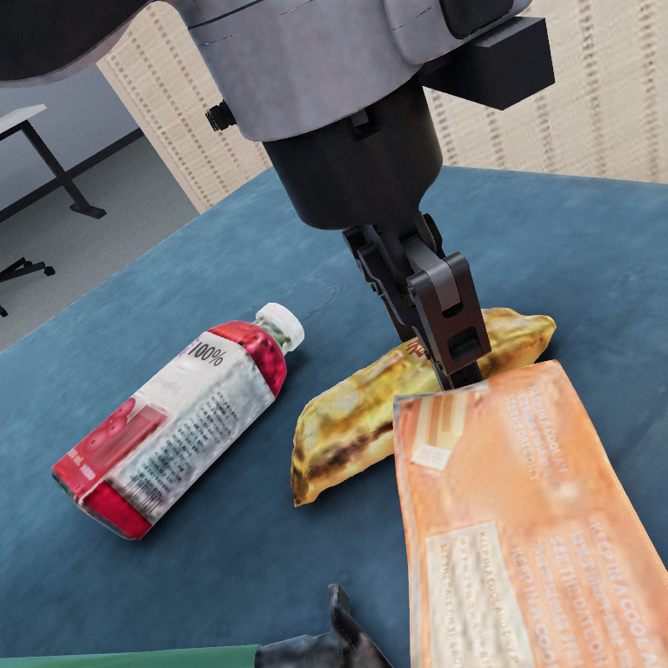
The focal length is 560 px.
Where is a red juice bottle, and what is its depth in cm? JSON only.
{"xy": [233, 362], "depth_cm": 36.9}
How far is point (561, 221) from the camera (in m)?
0.444
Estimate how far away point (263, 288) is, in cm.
54.6
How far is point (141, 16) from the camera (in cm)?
88.7
